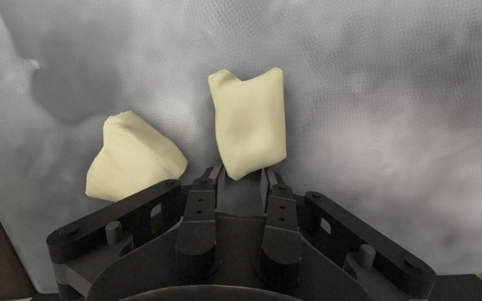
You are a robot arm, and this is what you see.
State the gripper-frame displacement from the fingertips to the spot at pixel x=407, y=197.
The move is 144 mm to the right, 21 mm down and 12 mm forward.
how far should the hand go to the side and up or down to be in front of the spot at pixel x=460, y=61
Translate 156 mm to the right and 88 mm up.
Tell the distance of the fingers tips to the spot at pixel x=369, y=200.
That's about 116 mm.
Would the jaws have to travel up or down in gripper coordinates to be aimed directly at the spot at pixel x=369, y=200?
To aim directly at the spot at pixel x=369, y=200, the end effector must shift, in its own frame, down.
